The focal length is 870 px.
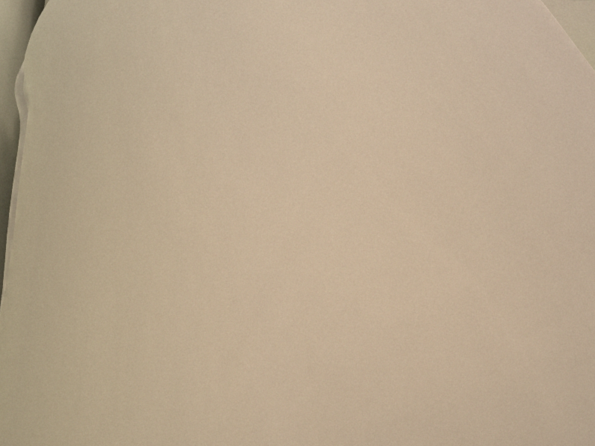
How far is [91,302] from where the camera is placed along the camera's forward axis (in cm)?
31.9

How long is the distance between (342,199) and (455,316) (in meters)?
0.064

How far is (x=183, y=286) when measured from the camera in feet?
1.006

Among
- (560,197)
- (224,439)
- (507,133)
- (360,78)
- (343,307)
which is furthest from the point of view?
(360,78)

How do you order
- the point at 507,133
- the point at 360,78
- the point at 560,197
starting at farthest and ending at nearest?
the point at 360,78 → the point at 507,133 → the point at 560,197

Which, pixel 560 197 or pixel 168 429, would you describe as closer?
pixel 168 429

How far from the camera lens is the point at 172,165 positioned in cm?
34.9

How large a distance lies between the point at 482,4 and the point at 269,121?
0.146m

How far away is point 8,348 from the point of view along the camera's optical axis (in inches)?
13.53

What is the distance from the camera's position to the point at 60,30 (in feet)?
1.578

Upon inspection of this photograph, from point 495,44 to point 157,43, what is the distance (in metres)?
0.158

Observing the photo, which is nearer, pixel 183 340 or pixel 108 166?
pixel 183 340

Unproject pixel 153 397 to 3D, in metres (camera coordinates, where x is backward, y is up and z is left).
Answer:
(-0.283, -0.057, 0.047)

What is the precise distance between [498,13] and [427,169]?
0.445ft

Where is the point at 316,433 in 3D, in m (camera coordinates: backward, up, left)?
(-0.266, -0.064, -0.006)

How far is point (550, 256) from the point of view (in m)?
0.307

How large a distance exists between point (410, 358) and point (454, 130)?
0.113 metres

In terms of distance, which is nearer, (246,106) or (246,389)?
(246,389)

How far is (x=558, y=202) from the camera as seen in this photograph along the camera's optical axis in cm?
32.6

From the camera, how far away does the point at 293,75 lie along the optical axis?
1.248ft

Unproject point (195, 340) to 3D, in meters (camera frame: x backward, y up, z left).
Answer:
(-0.291, -0.039, 0.034)

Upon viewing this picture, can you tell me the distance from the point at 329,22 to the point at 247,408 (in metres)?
0.210

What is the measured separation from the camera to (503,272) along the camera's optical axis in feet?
0.989
